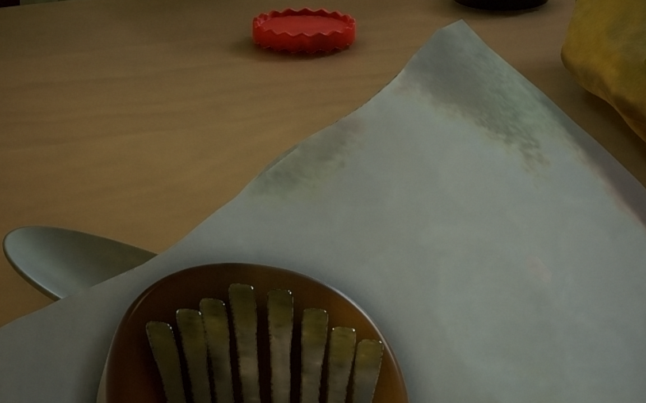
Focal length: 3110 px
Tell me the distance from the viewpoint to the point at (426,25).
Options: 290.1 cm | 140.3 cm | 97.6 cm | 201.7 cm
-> 97.6 cm
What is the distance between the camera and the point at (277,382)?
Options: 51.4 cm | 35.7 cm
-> 51.4 cm
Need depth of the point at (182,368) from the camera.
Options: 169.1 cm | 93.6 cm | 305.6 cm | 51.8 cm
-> 51.8 cm
